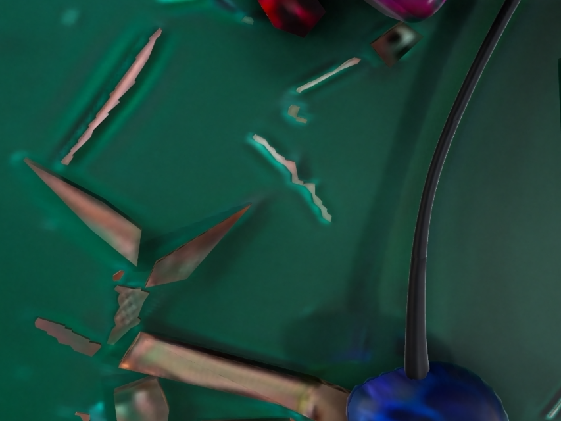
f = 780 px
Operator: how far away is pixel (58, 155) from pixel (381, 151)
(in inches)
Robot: 3 inches
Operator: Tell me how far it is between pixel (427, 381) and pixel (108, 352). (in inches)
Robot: 3 inches
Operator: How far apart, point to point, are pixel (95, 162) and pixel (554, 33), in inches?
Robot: 5 inches
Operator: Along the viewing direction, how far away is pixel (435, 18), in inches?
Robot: 8 inches
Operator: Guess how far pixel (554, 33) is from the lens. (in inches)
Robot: 8 inches
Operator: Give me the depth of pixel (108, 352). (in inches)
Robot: 8 inches
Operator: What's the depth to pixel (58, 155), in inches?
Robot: 8 inches
